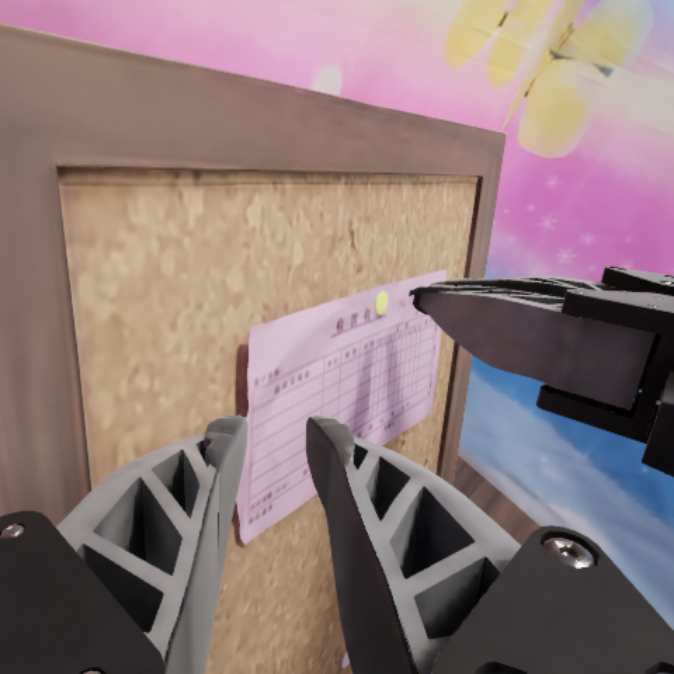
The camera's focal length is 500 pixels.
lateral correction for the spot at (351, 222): right
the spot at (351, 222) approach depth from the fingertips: 9.6 cm
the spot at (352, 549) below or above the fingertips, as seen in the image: below
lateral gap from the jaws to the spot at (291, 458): right 0.5 cm
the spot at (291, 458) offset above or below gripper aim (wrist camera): down 4.2 cm
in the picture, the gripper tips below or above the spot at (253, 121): below
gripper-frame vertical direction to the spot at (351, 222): up
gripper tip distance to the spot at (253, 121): 9.0 cm
